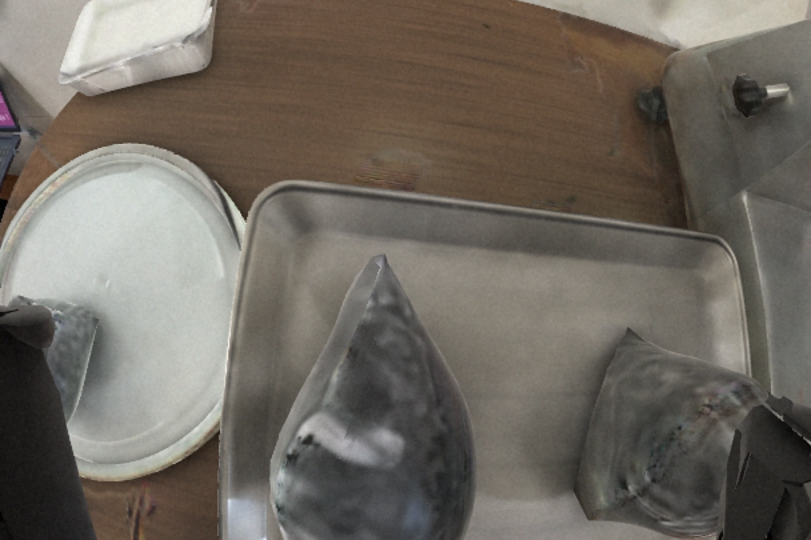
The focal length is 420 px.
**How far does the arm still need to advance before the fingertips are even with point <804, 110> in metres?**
0.165

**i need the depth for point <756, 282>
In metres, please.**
0.282

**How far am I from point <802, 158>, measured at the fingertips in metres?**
0.385

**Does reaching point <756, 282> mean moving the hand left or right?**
right

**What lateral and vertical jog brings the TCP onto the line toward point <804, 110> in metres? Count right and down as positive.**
+0.317, -0.138

